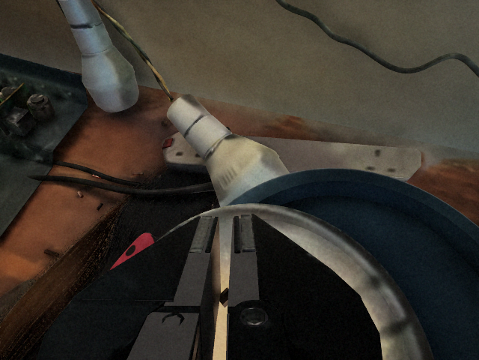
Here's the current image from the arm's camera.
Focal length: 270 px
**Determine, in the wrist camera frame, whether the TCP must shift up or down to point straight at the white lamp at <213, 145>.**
up

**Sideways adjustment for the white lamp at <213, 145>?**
1.8 cm to the left

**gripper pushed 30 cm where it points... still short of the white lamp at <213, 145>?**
no

